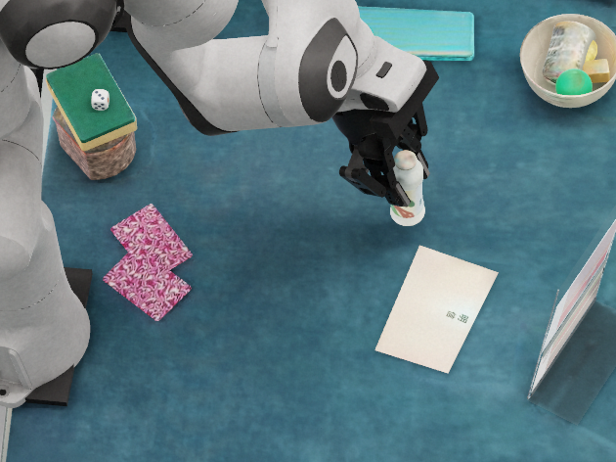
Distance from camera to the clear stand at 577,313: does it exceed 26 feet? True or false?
False.
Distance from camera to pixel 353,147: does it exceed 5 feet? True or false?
True.
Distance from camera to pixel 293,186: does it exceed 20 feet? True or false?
False.
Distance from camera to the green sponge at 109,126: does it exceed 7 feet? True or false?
True.
